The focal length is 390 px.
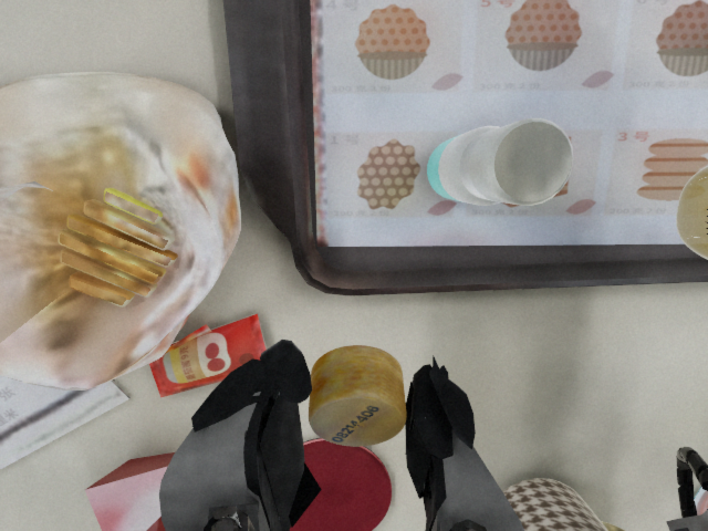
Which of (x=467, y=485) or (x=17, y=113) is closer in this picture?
(x=467, y=485)

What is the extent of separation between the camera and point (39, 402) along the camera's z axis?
0.907ft

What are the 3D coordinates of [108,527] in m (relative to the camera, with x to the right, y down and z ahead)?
(-0.152, 0.163, 0.244)

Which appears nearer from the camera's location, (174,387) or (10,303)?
(10,303)

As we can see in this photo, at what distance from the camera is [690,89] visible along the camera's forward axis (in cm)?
23.1

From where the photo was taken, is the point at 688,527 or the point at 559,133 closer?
the point at 559,133

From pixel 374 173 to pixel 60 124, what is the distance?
0.180 m

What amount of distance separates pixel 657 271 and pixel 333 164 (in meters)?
0.214

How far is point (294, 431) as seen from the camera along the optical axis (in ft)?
0.350

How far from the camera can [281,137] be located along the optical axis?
224 millimetres

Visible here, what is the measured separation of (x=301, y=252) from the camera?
0.239m

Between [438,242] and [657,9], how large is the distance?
17.8 cm

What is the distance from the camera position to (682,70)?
0.751ft

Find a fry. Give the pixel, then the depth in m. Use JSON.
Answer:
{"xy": [137, 263], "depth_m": 0.226}

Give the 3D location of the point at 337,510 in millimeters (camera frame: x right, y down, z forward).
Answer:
(-12, 185, 296)

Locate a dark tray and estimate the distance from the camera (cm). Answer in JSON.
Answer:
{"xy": [274, 40], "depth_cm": 21.3}

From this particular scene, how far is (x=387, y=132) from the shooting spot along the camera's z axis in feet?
0.782

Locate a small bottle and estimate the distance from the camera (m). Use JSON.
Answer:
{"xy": [457, 181], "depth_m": 0.184}

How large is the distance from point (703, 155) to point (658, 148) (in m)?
0.028

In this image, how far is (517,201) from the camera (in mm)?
144
